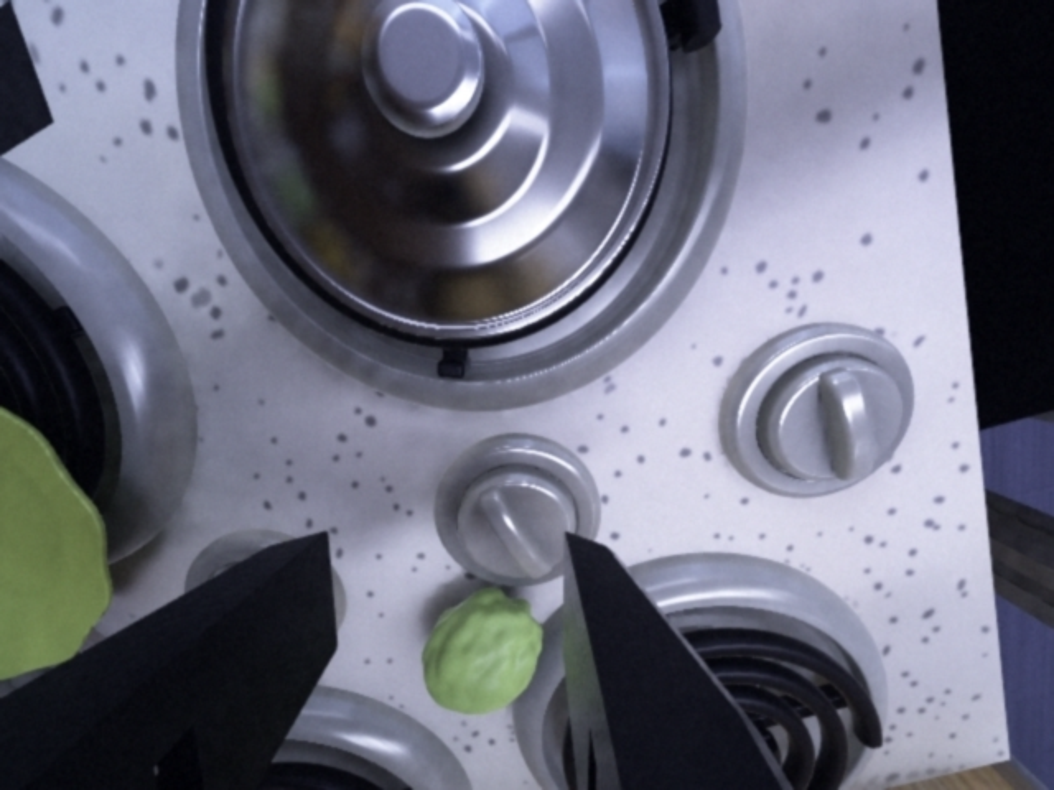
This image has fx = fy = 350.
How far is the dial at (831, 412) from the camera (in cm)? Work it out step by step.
Actual size ≈ 3.6 cm
Endpoints: (800, 477), (859, 358)
Size in pixels = √((859 - 800)² + (477 - 358)²) = 133 px
Depth = focal length × actual size / size in pixels = 350 × 3.6 / 133 = 9.5 cm
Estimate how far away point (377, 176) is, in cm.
6.6
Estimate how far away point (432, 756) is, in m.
0.140
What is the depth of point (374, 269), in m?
0.075
